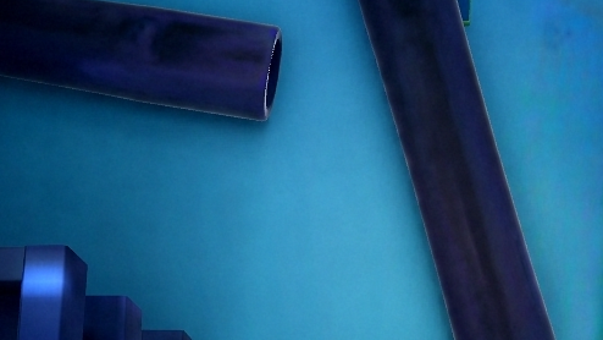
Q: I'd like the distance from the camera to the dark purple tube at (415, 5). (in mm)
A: 434
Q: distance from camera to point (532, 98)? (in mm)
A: 456
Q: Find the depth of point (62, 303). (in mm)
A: 255
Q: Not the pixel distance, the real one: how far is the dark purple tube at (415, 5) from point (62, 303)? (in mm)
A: 214
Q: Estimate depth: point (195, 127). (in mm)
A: 459
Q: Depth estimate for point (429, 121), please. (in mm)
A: 425
